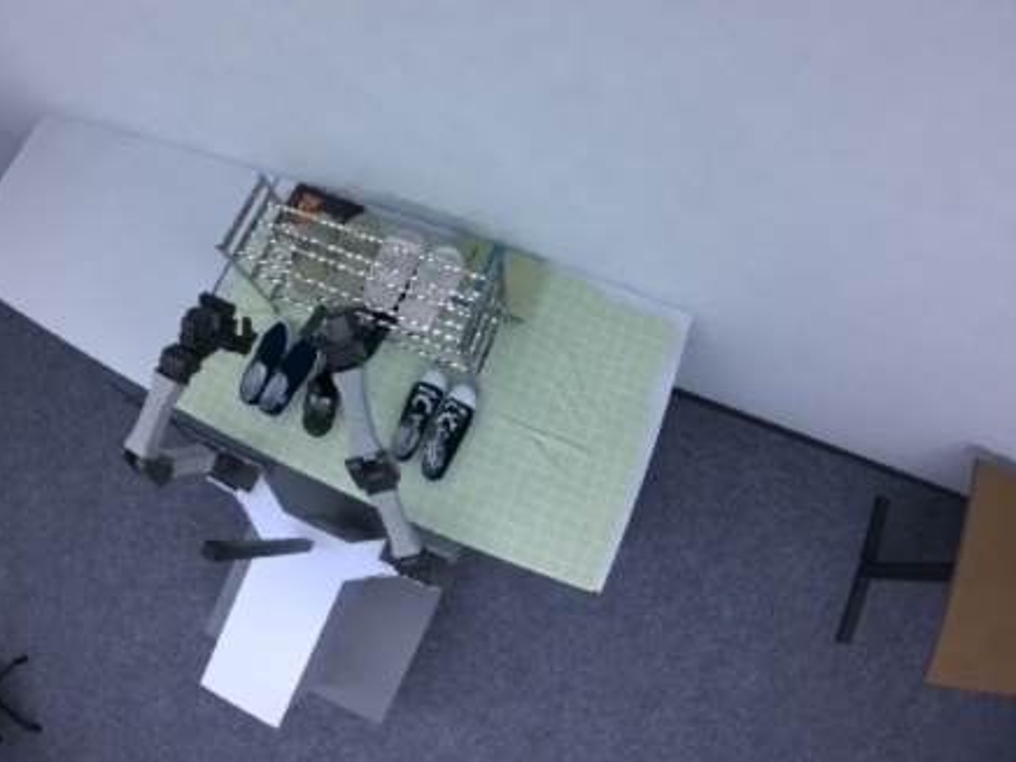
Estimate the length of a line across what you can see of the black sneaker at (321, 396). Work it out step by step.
Actual size ≈ 18.1 cm
Edge pixels: (321, 368), (321, 435)
Apparent size = 435 - 368 = 67 px
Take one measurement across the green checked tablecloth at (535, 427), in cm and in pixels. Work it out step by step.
Actual size ≈ 78.3 cm
Edge pixels: (486, 552), (592, 286)
Apparent size = √((592 - 486)² + (552 - 286)²) = 286 px
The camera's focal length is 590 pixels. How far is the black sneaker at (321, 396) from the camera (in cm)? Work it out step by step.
Depth = focal length · actual size / apparent size = 590 · 18.1 / 67 = 159.4 cm
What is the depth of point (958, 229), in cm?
77.5
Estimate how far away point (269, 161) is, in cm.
179.2
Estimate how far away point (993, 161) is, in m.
0.61
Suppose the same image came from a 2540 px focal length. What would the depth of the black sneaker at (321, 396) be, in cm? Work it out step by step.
Depth = focal length · actual size / apparent size = 2540 · 18.1 / 67 = 686.2 cm
